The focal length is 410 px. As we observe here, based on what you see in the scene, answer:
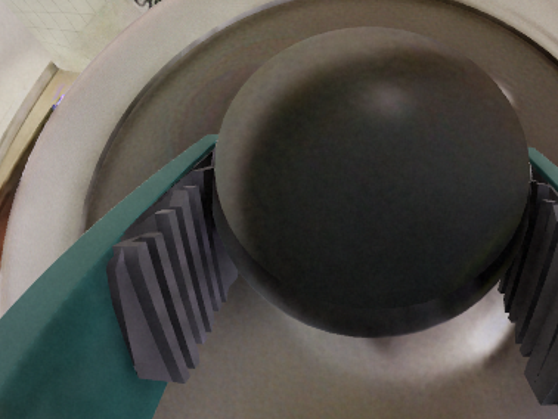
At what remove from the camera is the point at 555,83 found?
9.6 cm

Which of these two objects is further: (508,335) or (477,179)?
(508,335)

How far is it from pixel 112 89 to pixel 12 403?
0.12 meters

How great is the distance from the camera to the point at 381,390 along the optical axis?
0.254ft

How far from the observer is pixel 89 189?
0.366ft

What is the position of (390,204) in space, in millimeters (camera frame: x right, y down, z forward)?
(15, -1, 52)

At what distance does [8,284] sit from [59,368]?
12.5cm

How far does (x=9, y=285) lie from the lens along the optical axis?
0.417 feet

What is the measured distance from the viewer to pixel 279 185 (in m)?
0.06

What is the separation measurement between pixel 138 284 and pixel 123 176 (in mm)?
73

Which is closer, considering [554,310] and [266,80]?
[554,310]

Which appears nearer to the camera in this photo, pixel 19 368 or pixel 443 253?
pixel 19 368

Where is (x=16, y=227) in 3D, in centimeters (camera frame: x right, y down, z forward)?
(-10.0, 0.2, 13.4)

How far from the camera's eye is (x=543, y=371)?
1.68 inches

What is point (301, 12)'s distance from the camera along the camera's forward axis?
0.12m

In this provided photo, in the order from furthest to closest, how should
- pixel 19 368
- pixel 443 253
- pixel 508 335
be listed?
1. pixel 508 335
2. pixel 443 253
3. pixel 19 368

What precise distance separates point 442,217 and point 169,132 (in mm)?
82

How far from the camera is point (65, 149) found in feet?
0.42

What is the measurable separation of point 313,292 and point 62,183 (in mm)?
103

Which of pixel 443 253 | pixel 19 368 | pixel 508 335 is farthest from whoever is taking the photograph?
pixel 508 335

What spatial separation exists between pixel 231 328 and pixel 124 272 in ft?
0.16

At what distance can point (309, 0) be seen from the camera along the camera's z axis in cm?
12.0

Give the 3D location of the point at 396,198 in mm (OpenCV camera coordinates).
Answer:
(15, -2, 52)
